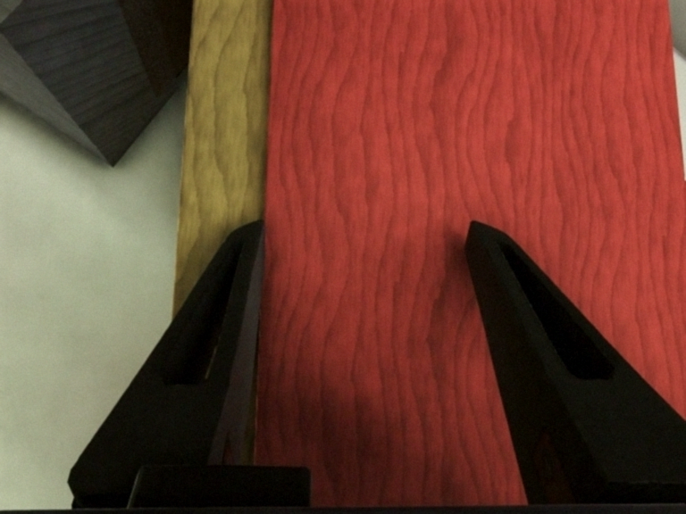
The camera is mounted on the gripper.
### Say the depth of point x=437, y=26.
Around 14.2 cm.

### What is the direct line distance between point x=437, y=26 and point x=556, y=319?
Around 9.2 cm.

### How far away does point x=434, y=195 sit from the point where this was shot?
Around 13.4 cm.

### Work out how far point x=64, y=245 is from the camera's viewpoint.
Around 19.5 cm.

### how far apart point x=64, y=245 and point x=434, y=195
Around 14.7 cm.

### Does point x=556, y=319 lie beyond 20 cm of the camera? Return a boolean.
False

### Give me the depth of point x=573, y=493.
Around 7.0 cm.

